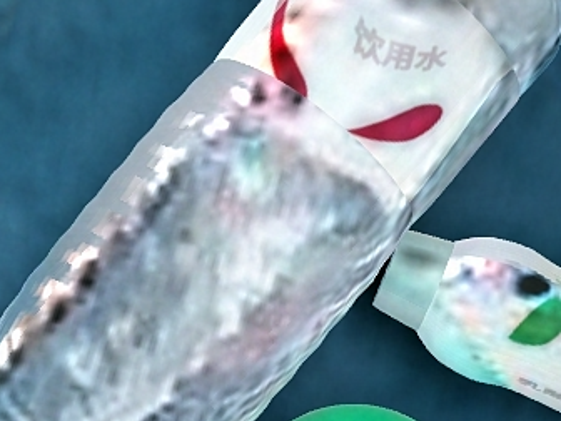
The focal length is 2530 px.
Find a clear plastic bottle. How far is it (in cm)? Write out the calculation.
Position in the image: (242, 216)
Edges: (155, 124), (358, 294)
Apparent size = sqrt((358 - 155)^2 + (294 - 124)^2) = 265 px
Actual size: about 6.9 cm
Depth = focal length * actual size / apparent size = 2530 * 6.9 / 265 = 65.9 cm
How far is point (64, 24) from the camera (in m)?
0.72
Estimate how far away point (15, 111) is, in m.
0.71
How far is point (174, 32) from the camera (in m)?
0.72
